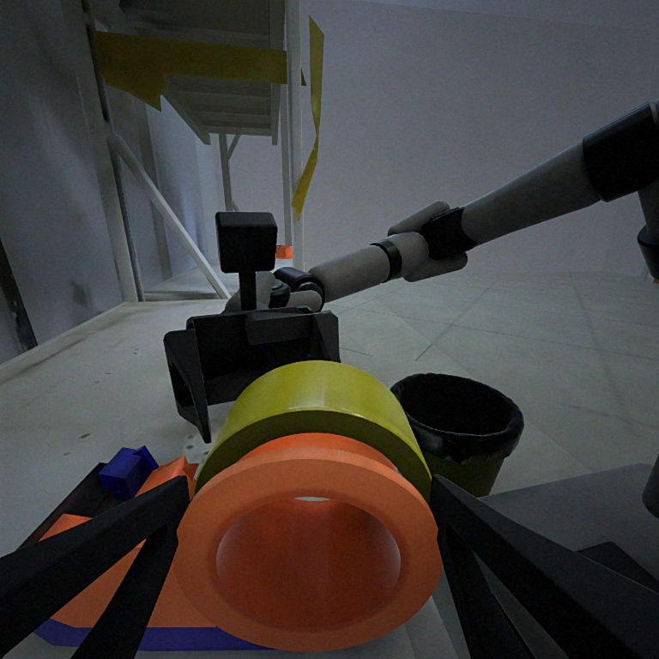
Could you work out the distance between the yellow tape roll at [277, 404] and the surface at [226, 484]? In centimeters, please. 3.1
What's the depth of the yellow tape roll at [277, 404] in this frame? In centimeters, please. 11.4
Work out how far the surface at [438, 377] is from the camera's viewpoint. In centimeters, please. 84.5
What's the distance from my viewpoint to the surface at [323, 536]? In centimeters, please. 14.6
